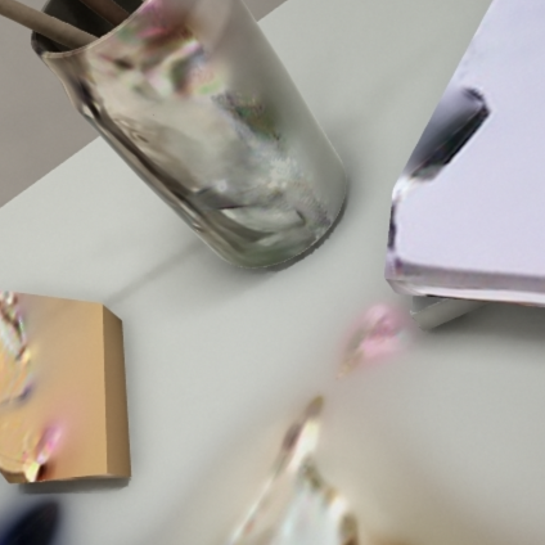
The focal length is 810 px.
nearest to cam (the surface at (x=393, y=232)|the tan jagged block seen at (x=48, y=387)) ... the surface at (x=393, y=232)
the surface at (x=30, y=363) or the surface at (x=414, y=310) in front ... the surface at (x=414, y=310)
the surface at (x=495, y=230) observed depth ... 9.2 inches
depth order the surface at (x=108, y=49) vs the surface at (x=332, y=156) - farther ... the surface at (x=332, y=156)
depth of the surface at (x=424, y=289) ... 9.4 inches
straight-line distance the surface at (x=424, y=289) to the tan jagged block seen at (x=48, y=387) ... 6.7 inches
point-to-point distance the surface at (x=108, y=49)–the surface at (x=414, y=310) ... 4.8 inches
the surface at (x=495, y=230)–the surface at (x=332, y=156) distance ... 3.7 inches
